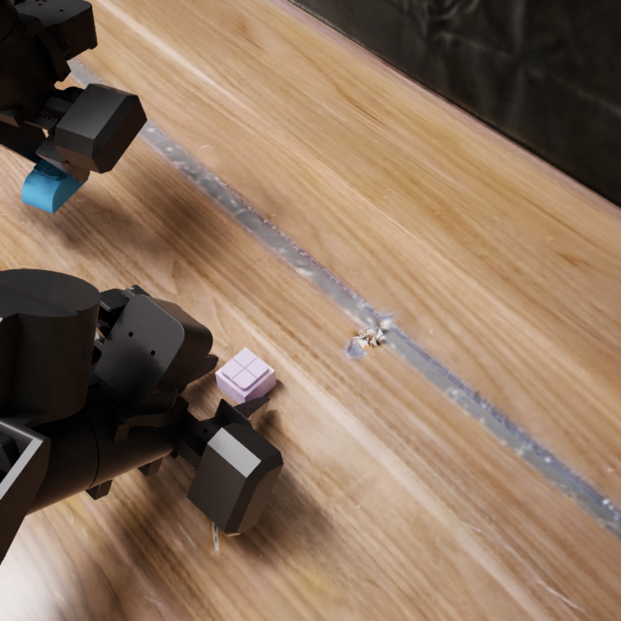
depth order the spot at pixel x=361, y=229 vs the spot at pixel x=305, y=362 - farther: spot at pixel x=361, y=229
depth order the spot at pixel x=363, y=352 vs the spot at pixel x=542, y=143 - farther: spot at pixel x=542, y=143
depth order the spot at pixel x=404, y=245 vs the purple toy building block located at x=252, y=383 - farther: spot at pixel x=404, y=245
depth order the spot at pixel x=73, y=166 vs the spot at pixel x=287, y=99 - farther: spot at pixel x=287, y=99
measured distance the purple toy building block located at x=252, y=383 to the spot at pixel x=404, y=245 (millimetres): 204
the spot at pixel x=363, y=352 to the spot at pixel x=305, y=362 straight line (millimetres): 47
